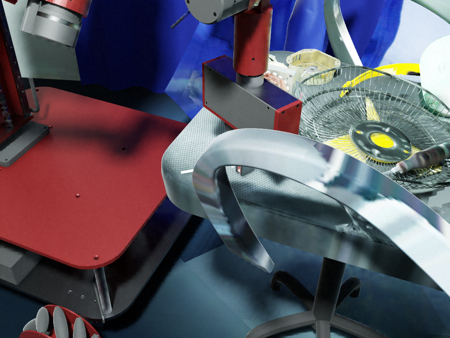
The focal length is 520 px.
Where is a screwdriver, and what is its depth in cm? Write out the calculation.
Pixel: (437, 155)
Edge pixels: (414, 153), (420, 169)
Size in pixels = sqrt((420 - 414)^2 + (169 - 153)^2) = 17 px
Physical size ≈ 2.5 cm
Distance = focal length * physical size / size in pixels = 520 * 2.5 / 17 = 76.5 cm
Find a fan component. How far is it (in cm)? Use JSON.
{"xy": [361, 126], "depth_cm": 85.5}
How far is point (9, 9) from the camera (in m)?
2.05
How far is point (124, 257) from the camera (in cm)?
129.0
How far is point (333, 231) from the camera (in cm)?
72.2
